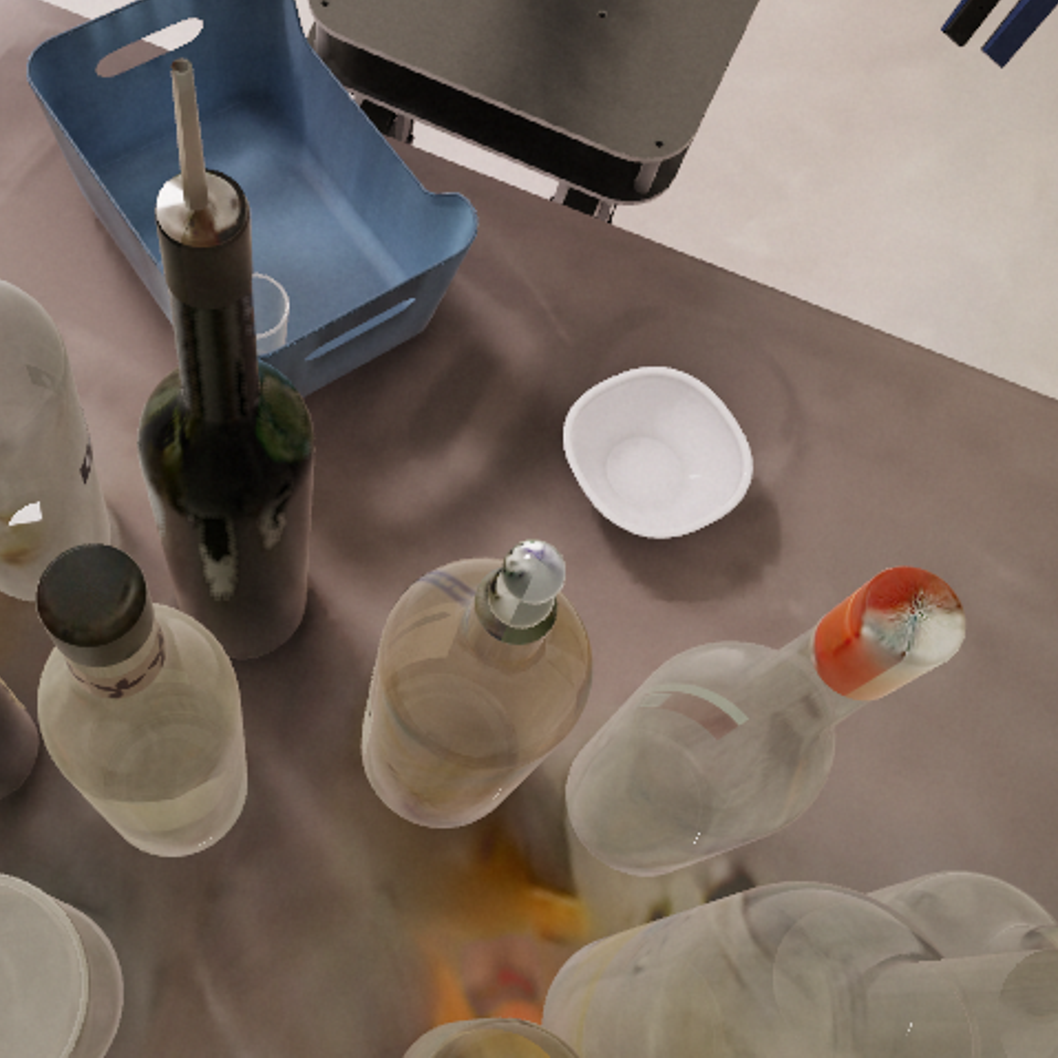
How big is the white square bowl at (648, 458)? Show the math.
Real size ≈ 10.2 cm
Opposite edges: (618, 373), (696, 529)
Size in pixels = √((696 − 618)² + (529 − 373)²) = 174 px
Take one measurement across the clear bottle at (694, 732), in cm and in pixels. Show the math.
Real size ≈ 7.8 cm
Opposite edges: (644, 682), (787, 825)
Size in pixels = √((787 − 644)² + (825 − 682)²) = 202 px
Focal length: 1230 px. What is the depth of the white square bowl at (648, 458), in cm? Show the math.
Distance = focal length × real size ÷ size in pixels = 1230 × 10.2 ÷ 174 = 72.1 cm
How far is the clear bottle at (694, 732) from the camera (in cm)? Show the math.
Distance = focal length × real size ÷ size in pixels = 1230 × 7.8 ÷ 202 = 47.5 cm
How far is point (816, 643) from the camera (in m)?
0.392
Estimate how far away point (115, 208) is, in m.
0.647
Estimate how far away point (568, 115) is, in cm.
149.1
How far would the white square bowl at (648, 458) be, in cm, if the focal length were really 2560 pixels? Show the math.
Distance = focal length × real size ÷ size in pixels = 2560 × 10.2 ÷ 174 = 150.1 cm
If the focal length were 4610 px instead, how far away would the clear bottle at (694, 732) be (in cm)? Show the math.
Distance = focal length × real size ÷ size in pixels = 4610 × 7.8 ÷ 202 = 178.0 cm
